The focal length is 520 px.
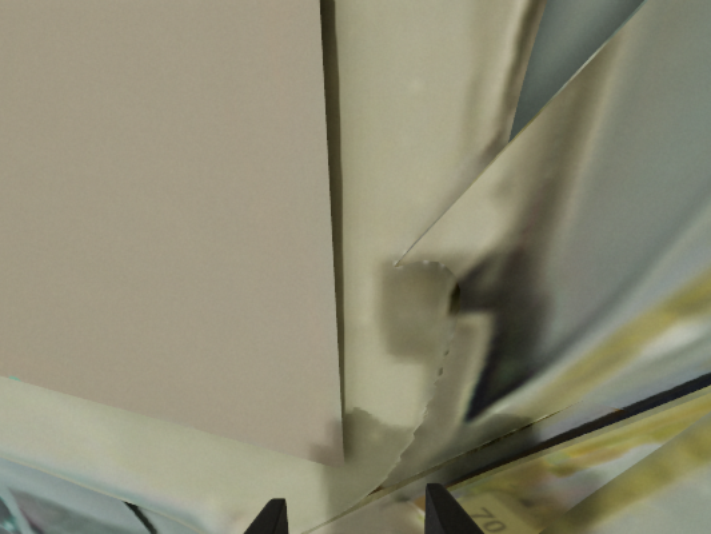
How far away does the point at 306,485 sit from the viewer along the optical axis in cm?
25.2

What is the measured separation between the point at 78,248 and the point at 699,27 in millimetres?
191

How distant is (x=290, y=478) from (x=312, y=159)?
17.6 centimetres

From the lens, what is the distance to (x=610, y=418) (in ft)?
0.57

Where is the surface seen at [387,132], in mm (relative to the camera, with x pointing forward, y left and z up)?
(144, -9, 37)

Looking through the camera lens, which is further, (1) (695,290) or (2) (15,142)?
(2) (15,142)

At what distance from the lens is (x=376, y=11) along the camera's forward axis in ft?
0.40

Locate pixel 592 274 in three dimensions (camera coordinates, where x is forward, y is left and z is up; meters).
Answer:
(0.143, -0.065, -0.002)

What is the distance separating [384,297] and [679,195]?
8.5cm

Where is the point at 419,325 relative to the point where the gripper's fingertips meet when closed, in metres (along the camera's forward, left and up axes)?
(0.061, -0.020, 0.032)

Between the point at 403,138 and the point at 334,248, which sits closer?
the point at 403,138

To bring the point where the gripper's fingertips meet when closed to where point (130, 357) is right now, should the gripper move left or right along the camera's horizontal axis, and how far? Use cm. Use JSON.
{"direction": "left", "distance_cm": 9.4}

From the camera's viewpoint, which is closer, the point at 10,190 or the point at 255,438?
the point at 10,190

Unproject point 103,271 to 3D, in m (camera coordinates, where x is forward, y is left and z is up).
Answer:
(0.190, 0.092, -0.002)

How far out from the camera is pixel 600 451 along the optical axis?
0.17m

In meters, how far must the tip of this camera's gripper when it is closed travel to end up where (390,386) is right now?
0.09

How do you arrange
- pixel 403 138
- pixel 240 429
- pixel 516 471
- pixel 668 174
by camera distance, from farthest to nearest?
pixel 240 429 → pixel 516 471 → pixel 403 138 → pixel 668 174

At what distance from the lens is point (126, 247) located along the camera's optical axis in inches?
7.03

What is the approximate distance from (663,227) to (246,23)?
11.2 cm

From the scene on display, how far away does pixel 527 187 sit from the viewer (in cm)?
13.4

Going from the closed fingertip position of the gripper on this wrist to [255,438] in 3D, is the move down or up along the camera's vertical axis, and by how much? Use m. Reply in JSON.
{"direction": "down", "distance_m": 0.024}

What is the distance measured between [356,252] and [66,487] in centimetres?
34.0

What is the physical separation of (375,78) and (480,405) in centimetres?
11.8

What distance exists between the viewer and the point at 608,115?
11.9cm

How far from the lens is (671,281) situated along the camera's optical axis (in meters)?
0.14

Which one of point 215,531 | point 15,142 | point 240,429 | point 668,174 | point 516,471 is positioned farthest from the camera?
point 215,531

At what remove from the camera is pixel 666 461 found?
15.7 centimetres
